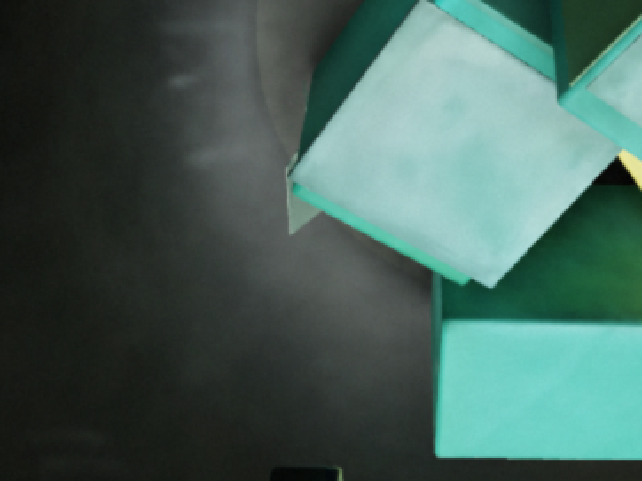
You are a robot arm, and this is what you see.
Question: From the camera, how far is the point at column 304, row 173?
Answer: About 0.14 m.

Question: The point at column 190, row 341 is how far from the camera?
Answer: About 0.18 m.

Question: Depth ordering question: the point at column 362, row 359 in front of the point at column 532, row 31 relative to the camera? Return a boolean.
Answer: False

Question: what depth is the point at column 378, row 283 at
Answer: About 0.19 m.

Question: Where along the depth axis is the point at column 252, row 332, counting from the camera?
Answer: About 0.18 m.

